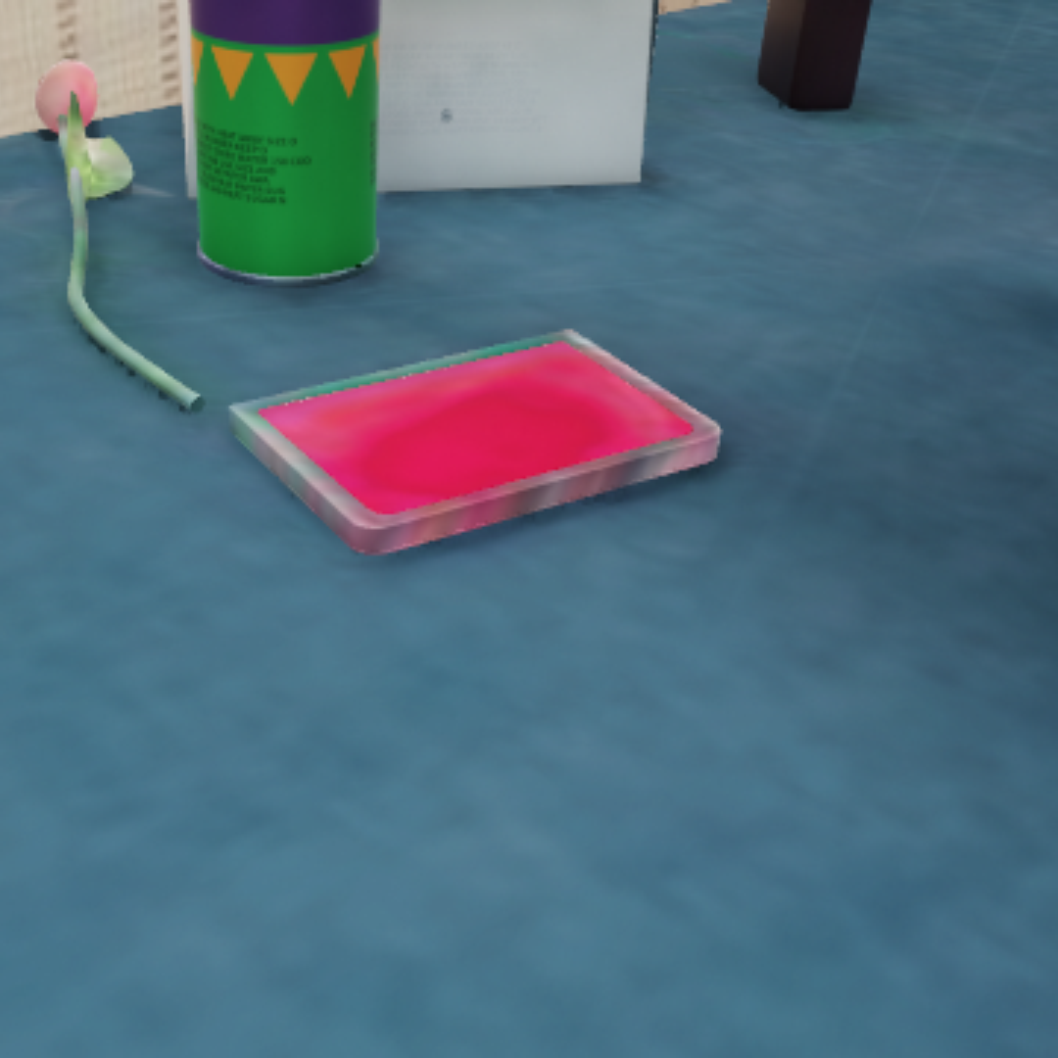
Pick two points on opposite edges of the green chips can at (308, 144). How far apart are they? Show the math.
True size ≈ 7.0 cm
Endpoints: (194, 144), (378, 144)
Size in the image = 378 − 194 = 184 px
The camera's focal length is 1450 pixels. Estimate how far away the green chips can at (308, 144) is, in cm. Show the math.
Depth = focal length × true size ÷ size in the image = 1450 × 7.0 ÷ 184 = 55.2 cm
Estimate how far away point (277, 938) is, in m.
0.28
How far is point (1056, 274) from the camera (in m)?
0.59
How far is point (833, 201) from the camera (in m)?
0.66
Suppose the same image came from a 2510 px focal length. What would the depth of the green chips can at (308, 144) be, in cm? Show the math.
Depth = focal length × true size ÷ size in the image = 2510 × 7.0 ÷ 184 = 95.5 cm
